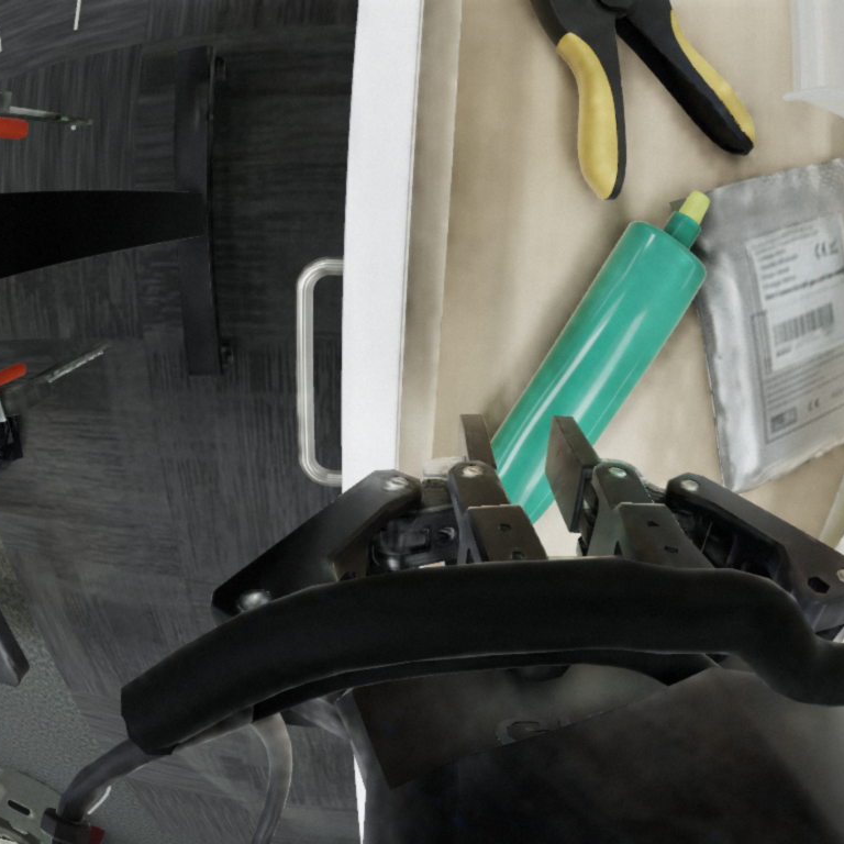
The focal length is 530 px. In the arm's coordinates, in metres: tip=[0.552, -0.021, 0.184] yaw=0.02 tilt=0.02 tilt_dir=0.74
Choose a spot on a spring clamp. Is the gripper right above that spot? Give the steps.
Spring clamp: at (711, 95)
Where the gripper would land: (477, 358)
Error right in the image: about 0.098 m
Error up in the image: about 0.142 m
Image right, in the arm's axes = (cos(yaw), sin(yaw)) = (cos(0.02), sin(0.02)) = (1.000, 0.020)
Image up, in the arm's axes = (-sin(yaw), cos(yaw)) = (-0.020, 1.000)
Move = error right * image right + error up * image up = 0.098 * (1.000, 0.020) + 0.142 * (-0.020, 1.000) = (0.095, 0.144) m
Goal = tip + move = (0.552, -0.021) + (0.095, 0.144) = (0.647, 0.123) m
Distance to move = sqrt(0.095^2 + 0.144^2) = 0.173 m
Lined up (within 0.02 m)? 0.173 >= 0.02, so no
